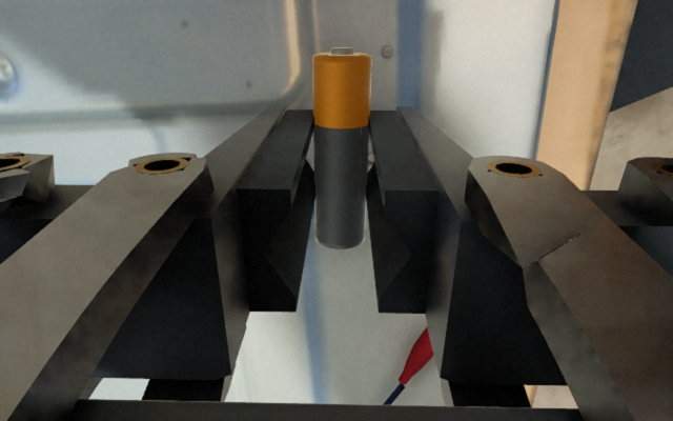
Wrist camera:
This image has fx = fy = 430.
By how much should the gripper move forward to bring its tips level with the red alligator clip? 2.0 cm
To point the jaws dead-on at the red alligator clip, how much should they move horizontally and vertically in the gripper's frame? right 3.1 cm, down 9.0 cm
